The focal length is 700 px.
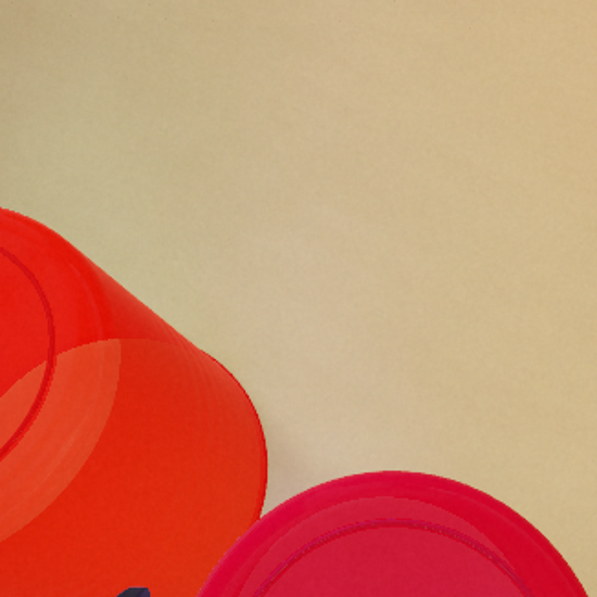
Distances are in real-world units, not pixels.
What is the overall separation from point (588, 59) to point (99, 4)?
0.158 m

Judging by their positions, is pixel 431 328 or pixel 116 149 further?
pixel 116 149

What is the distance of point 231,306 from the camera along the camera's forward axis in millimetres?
195

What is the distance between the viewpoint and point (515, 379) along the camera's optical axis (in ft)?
0.583

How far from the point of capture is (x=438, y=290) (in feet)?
0.626

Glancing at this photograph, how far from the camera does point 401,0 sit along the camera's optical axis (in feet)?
0.775

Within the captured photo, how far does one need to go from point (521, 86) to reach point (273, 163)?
0.266 ft

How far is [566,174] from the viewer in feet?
0.665

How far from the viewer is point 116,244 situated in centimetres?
20.7

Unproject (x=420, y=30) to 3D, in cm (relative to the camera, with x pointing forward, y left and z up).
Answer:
(23.0, -4.0, 8.6)

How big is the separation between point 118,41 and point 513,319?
152 millimetres

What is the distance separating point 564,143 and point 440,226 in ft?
0.158

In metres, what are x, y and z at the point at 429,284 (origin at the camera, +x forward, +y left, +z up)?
(0.192, -0.037, 0.004)

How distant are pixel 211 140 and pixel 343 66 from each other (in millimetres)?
48

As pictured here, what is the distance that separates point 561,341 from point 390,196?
0.211 feet

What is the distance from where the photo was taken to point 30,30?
0.797ft

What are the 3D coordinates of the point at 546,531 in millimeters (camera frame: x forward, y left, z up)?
(161, -61, -57)

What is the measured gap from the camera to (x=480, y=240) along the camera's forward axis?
0.196 meters

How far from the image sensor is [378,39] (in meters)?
0.230
